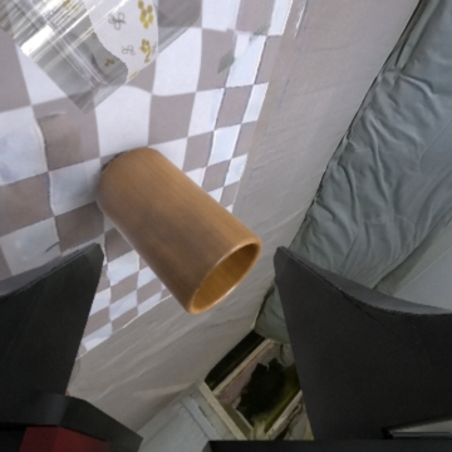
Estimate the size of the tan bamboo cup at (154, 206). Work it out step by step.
Actual size ≈ 13.6 cm
Opposite edges: (110, 162), (235, 287)
Size in pixels = √((235 - 110)² + (287 - 162)²) = 177 px
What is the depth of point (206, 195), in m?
0.22
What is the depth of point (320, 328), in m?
0.10
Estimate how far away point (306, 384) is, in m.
0.11
